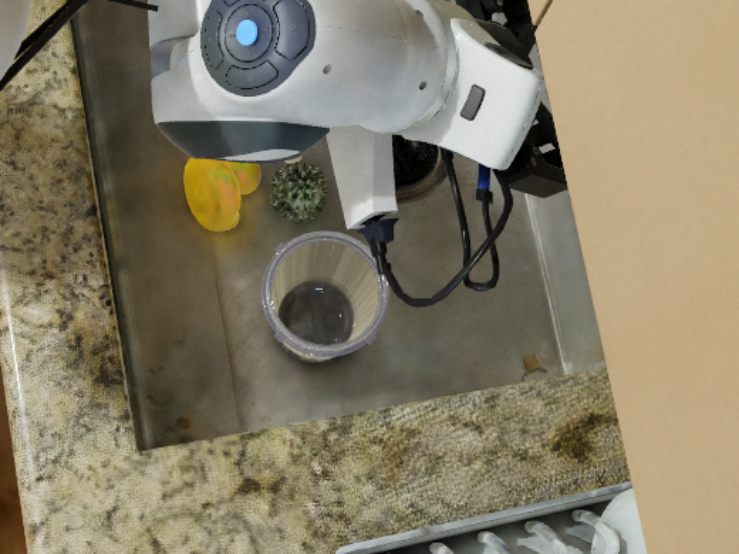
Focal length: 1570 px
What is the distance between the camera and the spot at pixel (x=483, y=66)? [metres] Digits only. 0.943
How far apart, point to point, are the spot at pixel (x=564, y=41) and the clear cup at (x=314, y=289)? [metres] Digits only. 0.789
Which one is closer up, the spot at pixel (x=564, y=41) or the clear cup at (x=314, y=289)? spot at pixel (x=564, y=41)
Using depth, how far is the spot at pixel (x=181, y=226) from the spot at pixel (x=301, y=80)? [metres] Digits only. 0.593
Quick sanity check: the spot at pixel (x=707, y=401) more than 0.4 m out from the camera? Yes.
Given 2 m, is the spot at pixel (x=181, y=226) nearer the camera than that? Yes.
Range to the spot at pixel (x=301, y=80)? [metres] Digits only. 0.861
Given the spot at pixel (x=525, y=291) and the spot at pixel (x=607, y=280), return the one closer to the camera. spot at pixel (x=607, y=280)
